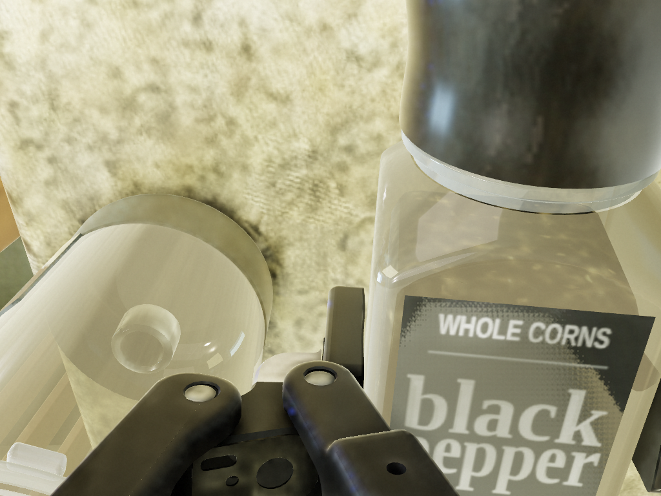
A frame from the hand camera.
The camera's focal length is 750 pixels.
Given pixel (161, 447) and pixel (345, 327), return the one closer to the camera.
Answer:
Pixel (161, 447)
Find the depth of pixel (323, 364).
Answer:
12.3 centimetres
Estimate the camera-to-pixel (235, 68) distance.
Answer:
23.2 centimetres
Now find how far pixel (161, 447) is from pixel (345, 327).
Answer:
4.9 centimetres
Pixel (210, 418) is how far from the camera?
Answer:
10.9 centimetres
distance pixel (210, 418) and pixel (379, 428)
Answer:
2.4 centimetres
